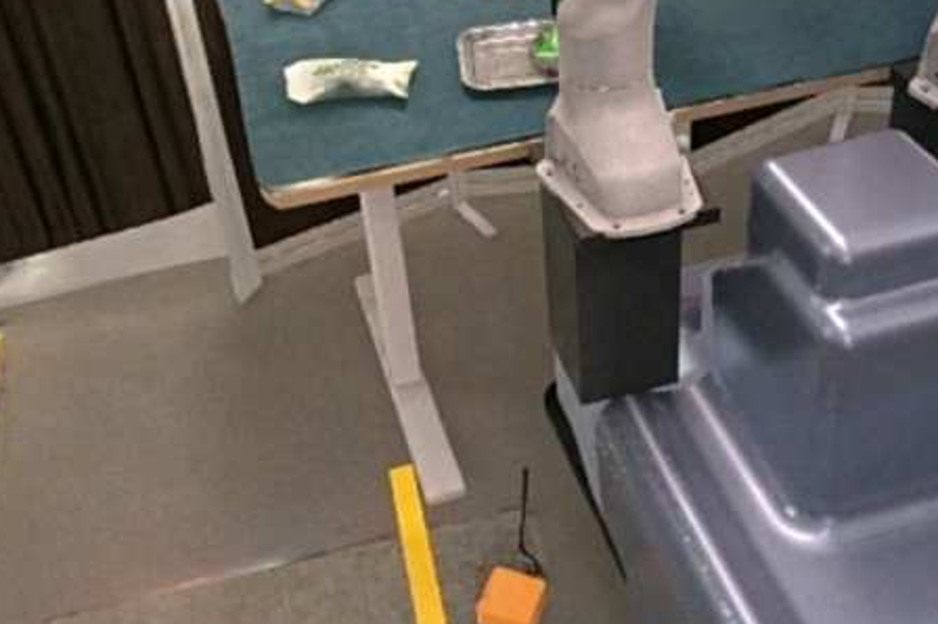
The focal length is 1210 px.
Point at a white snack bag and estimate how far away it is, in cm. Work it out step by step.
Position in the image: (327, 74)
Opposite edges: (286, 80), (407, 80)
Span in pixels = 407 - 286 = 121 px
Actual span ~ 17.6 cm
Distance = focal length * actual span / span in pixels = 1210 * 17.6 / 121 = 176.0 cm
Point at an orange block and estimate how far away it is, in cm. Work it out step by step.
Position in the image: (526, 595)
Opposite edges: (486, 587), (542, 609)
Span in pixels = sqrt((542 - 486)**2 + (609 - 587)**2) = 60 px
Actual span ~ 8.9 cm
Distance = focal length * actual span / span in pixels = 1210 * 8.9 / 60 = 179.5 cm
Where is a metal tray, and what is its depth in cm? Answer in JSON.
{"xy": [490, 45], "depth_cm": 183.0}
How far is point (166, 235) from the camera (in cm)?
243.0
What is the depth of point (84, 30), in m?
2.179
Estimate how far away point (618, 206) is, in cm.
140.5
